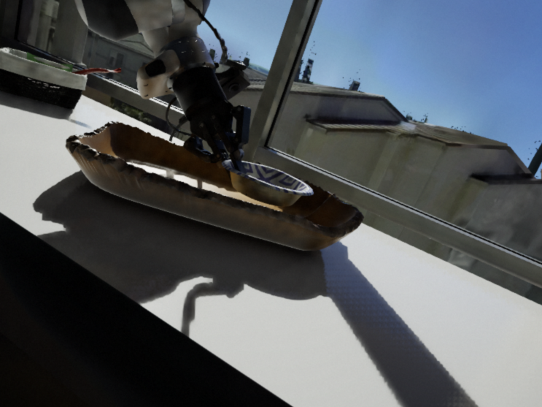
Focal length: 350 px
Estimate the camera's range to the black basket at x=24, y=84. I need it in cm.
81.6

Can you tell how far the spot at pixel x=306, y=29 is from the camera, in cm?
101.6

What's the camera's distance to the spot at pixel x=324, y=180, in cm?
100.2

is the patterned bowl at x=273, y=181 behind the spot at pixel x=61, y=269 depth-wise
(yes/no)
yes

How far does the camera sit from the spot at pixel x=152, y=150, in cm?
65.0

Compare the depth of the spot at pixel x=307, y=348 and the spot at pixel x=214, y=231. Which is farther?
spot at pixel x=214, y=231

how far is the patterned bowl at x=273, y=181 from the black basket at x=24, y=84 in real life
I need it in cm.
66.0

